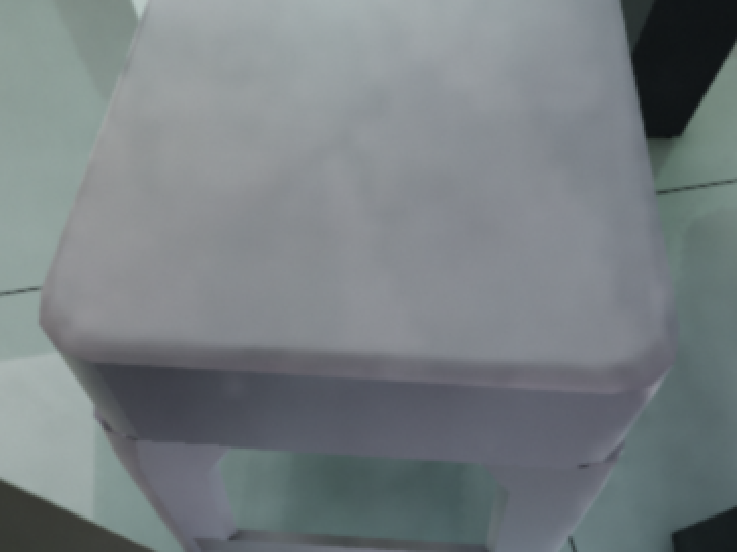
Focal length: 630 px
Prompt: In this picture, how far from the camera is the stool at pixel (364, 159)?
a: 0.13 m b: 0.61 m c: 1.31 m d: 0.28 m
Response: d

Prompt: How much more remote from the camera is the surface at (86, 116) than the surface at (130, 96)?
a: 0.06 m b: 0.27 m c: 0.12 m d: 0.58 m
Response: d

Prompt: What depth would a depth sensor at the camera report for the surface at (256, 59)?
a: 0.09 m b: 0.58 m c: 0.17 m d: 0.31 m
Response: d

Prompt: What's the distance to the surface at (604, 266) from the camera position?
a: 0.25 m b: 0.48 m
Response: a

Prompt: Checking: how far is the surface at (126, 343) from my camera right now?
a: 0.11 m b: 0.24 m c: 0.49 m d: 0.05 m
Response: b

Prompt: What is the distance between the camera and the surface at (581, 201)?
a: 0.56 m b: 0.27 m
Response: b

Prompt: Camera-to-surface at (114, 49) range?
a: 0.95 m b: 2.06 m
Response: a

